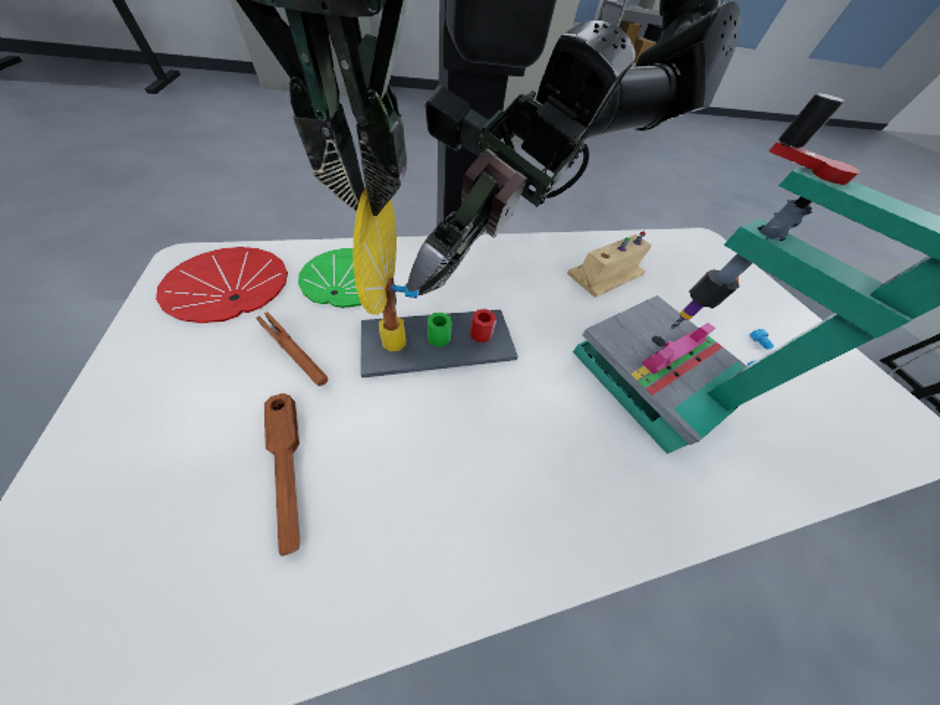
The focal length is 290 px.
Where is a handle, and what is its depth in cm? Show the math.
Position in the image: (285, 444)
Opposite edges: (281, 393), (283, 556)
Size in pixels = √((283 - 281)² + (556 - 393)²) = 163 px
True size ≈ 16.6 cm
Depth = focal length · true size / size in pixels = 290 · 16.6 / 163 = 29.5 cm
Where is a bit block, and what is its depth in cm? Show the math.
Position in the image: (611, 275)
Opposite edges: (577, 282), (651, 245)
Size in pixels = √((651 - 577)² + (282 - 245)²) = 83 px
True size ≈ 15.8 cm
Depth = focal length · true size / size in pixels = 290 · 15.8 / 83 = 55.2 cm
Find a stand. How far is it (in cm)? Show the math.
Position in the image: (379, 350)
Opposite edges: (361, 349), (509, 334)
Size in pixels = √((509 - 361)² + (349 - 334)²) = 149 px
True size ≈ 21.7 cm
Depth = focal length · true size / size in pixels = 290 · 21.7 / 149 = 42.2 cm
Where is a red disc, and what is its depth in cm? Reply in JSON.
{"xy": [182, 293], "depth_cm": 42.6}
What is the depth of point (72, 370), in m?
1.124
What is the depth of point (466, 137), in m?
0.352
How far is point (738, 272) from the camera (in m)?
0.294
